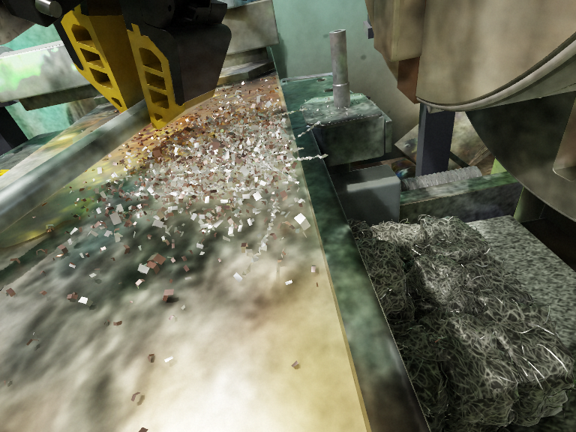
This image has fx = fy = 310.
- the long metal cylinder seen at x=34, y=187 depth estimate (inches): 5
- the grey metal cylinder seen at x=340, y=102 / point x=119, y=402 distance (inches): 13
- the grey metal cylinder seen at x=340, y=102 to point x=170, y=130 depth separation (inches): 4
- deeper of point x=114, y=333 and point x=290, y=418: point x=114, y=333
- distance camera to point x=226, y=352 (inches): 3
